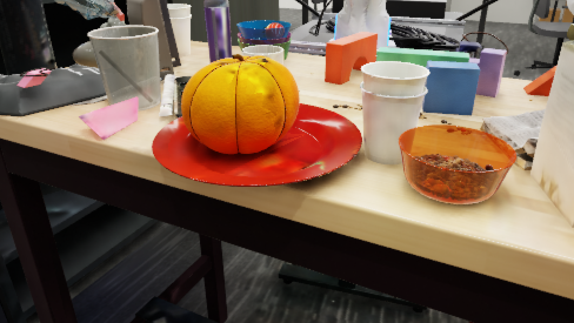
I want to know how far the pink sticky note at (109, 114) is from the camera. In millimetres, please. 636
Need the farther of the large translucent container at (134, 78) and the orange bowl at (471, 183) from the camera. large translucent container
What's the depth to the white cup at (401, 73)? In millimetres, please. 535
